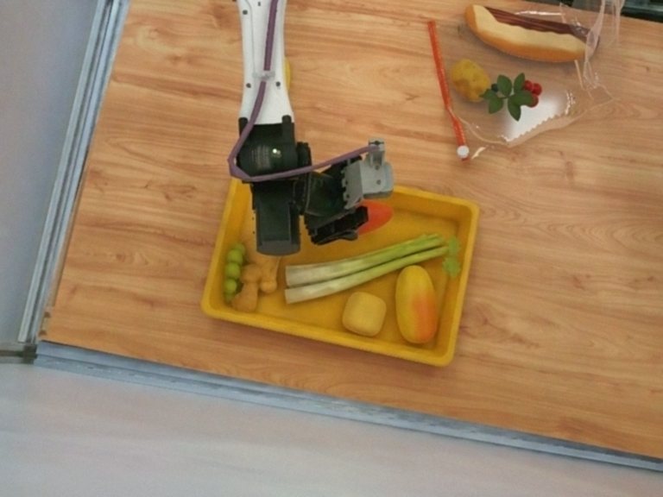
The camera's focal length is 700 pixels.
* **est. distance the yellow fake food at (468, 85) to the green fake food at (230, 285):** 49 centimetres
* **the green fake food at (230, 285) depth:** 108 centimetres
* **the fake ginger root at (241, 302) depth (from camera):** 108 centimetres
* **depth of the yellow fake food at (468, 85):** 112 centimetres
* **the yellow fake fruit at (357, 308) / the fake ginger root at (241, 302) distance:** 18 centimetres
